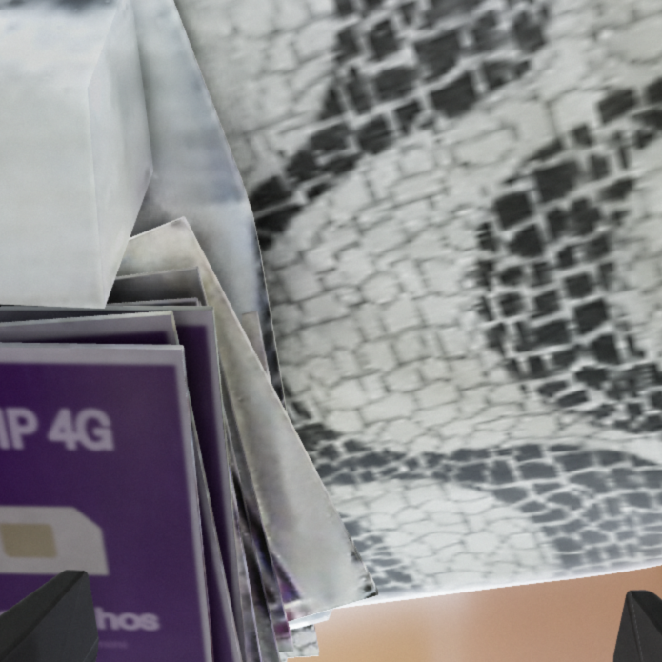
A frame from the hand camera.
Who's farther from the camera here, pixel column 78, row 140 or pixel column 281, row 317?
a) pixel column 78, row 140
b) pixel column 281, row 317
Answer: b
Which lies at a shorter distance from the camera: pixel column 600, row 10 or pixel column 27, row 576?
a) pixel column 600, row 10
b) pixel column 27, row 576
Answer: a
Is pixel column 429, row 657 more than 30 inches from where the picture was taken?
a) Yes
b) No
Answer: a
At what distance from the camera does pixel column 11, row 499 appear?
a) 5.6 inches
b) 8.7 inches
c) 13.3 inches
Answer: a
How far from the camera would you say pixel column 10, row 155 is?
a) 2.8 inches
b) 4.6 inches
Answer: b
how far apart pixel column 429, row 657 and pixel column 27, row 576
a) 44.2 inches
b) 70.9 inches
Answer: b
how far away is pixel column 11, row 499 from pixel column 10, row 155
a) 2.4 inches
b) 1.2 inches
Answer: a
